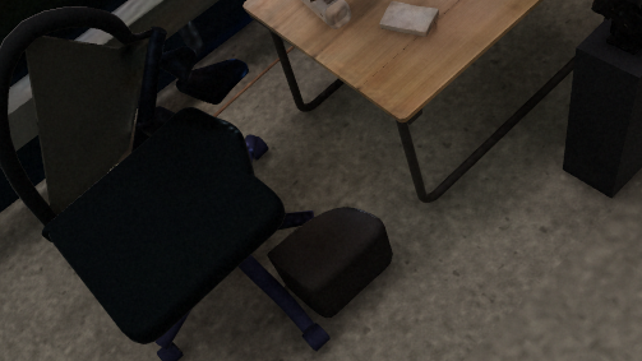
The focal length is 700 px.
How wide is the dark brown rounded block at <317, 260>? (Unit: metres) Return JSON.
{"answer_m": 0.28}
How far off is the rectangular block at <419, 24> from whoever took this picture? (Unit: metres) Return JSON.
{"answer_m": 1.54}
